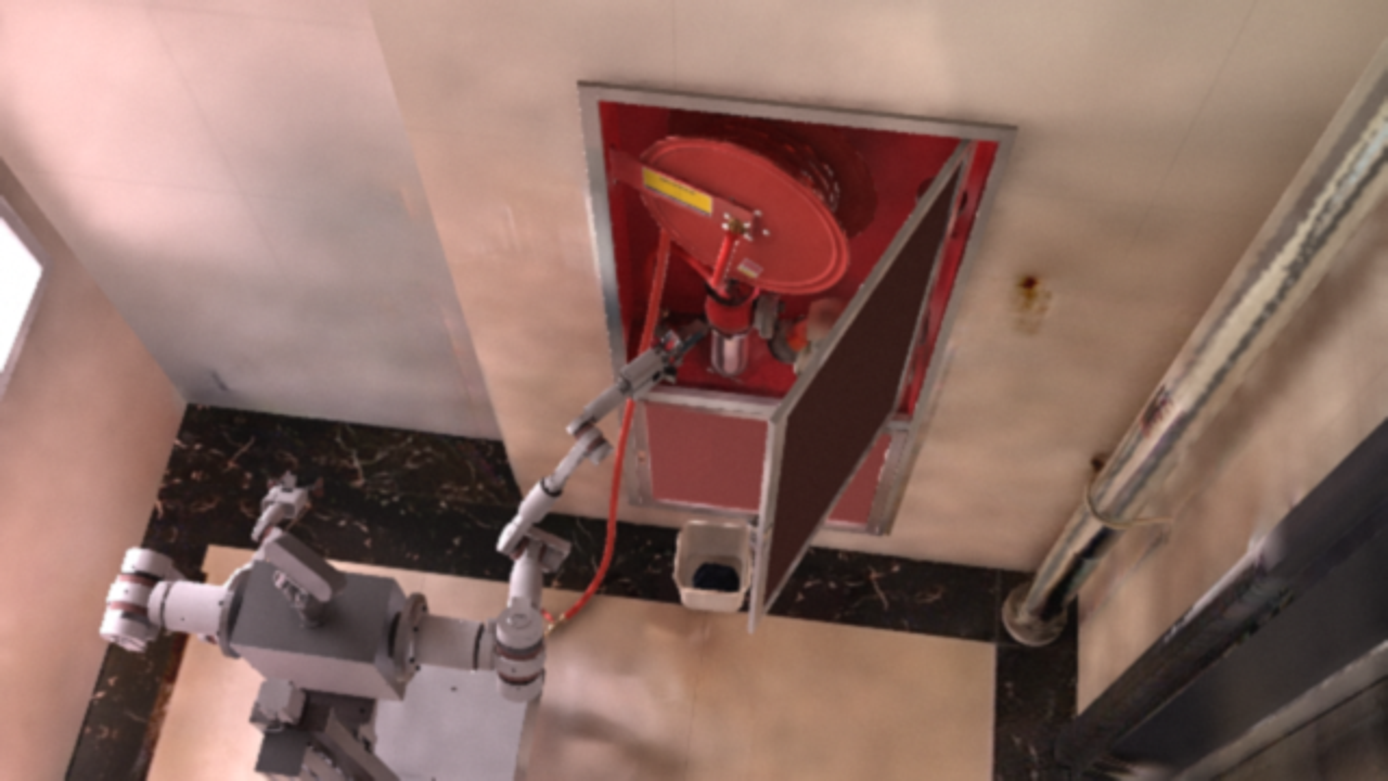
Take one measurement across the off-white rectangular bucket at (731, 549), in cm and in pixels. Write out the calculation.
True span ≈ 24.0 cm
Edge pixels: (709, 609), (717, 523)
Span in the image = √((717 − 709)² + (609 − 523)²) = 86 px
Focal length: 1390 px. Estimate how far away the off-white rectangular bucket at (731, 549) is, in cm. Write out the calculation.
Distance from the camera = focal length × true span ÷ span in the image = 1390 × 24.0 ÷ 86 = 387.9 cm
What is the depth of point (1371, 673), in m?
2.53
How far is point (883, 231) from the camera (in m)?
2.86
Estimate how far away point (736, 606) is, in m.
3.83
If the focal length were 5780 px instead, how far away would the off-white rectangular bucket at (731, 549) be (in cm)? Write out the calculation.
Distance from the camera = focal length × true span ÷ span in the image = 5780 × 24.0 ÷ 86 = 1613.0 cm
